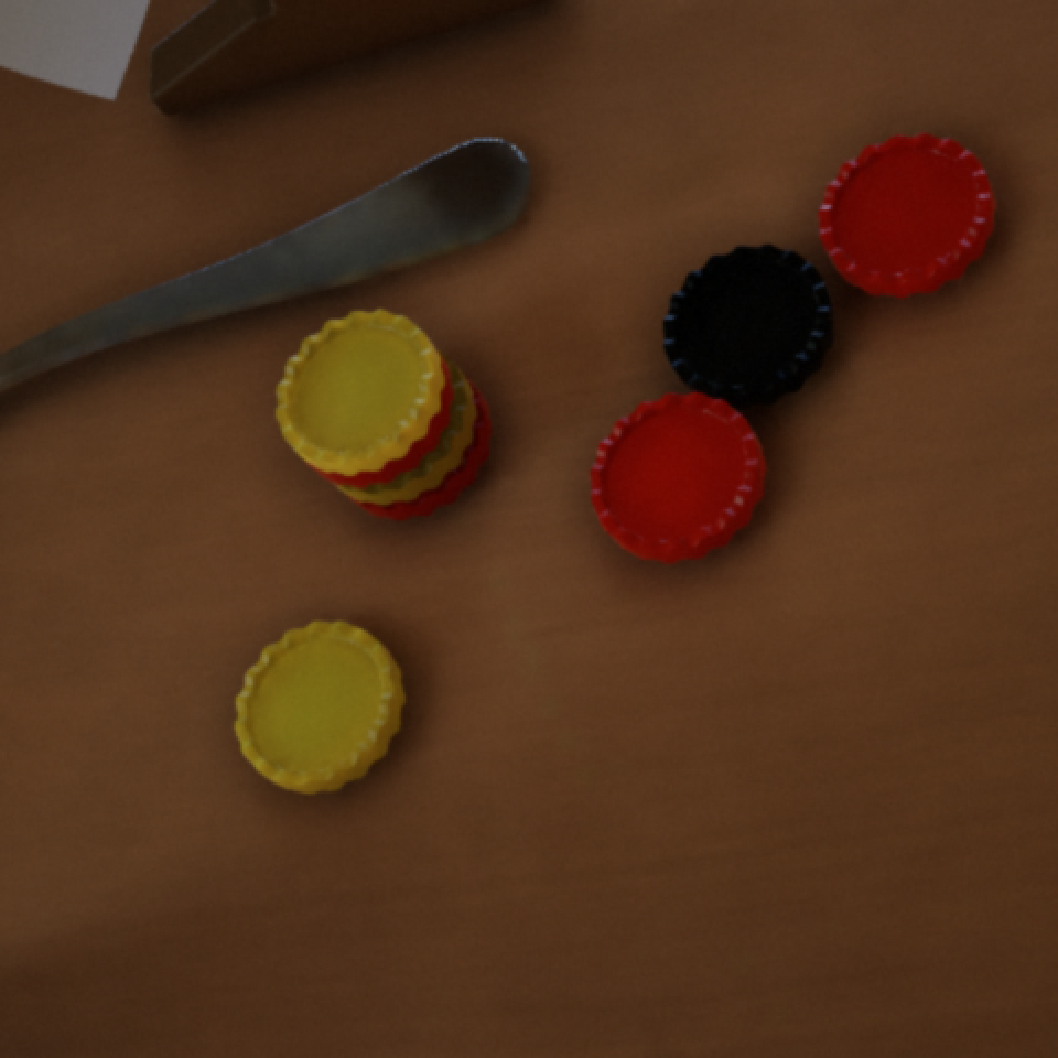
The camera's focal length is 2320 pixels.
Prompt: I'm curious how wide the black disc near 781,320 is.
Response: ~32 mm

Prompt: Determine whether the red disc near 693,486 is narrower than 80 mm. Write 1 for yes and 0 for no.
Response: 1

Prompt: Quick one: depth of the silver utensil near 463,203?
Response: ~468 mm

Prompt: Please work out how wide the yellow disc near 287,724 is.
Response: ~32 mm

